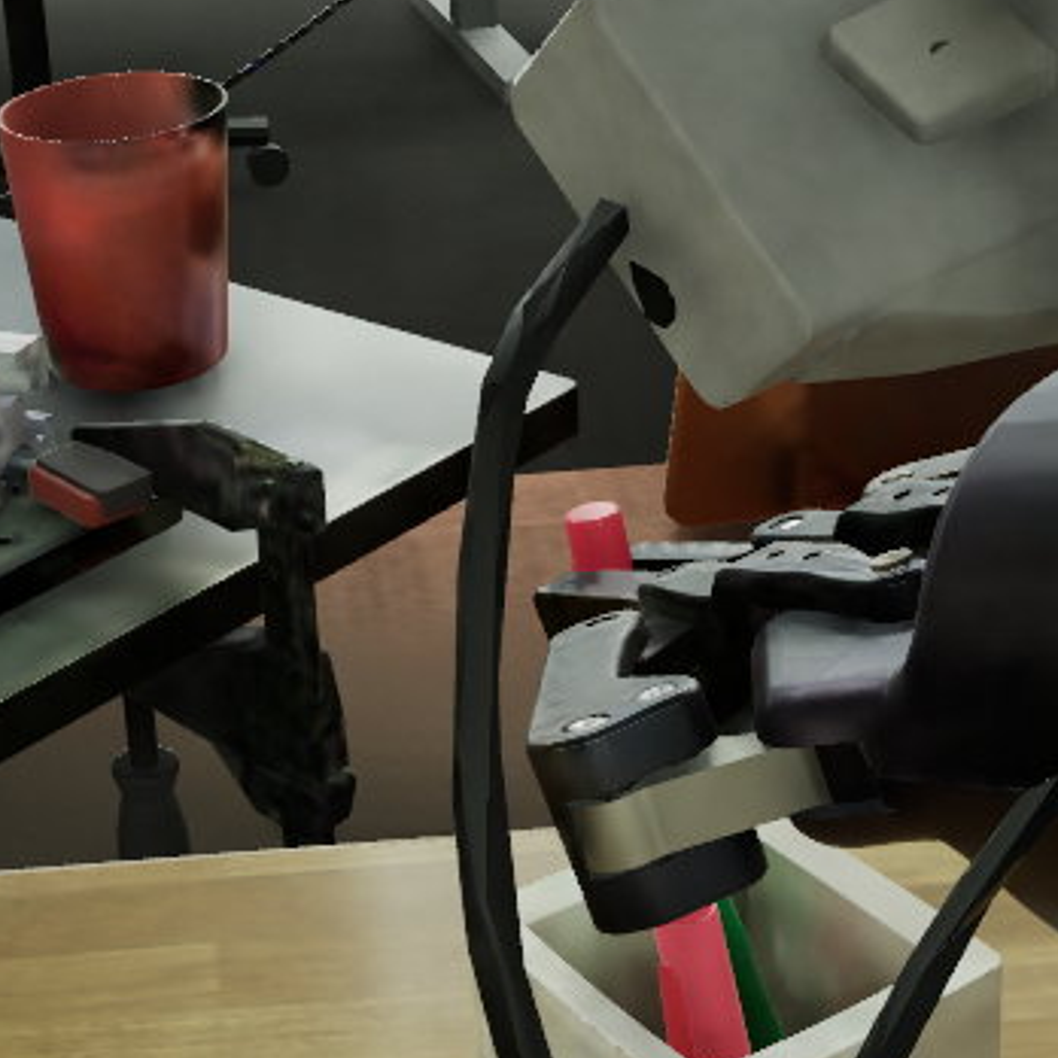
- Give me the width of the red cup, please. (in cm) No need to be exact.
= 7
- How long is the red cup in reality? (in cm) No need to be exact.
= 12
